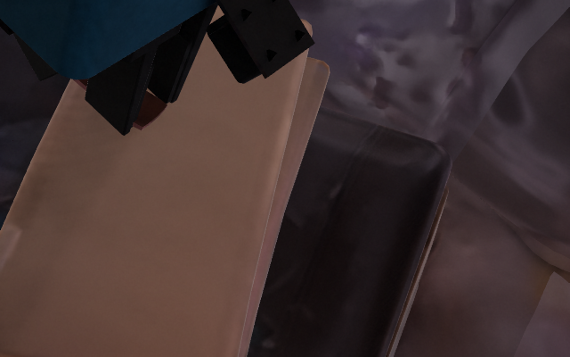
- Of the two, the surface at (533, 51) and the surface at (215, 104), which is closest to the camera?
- the surface at (215, 104)
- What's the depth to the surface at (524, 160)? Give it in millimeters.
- ~724 mm
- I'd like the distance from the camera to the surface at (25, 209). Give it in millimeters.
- ~431 mm
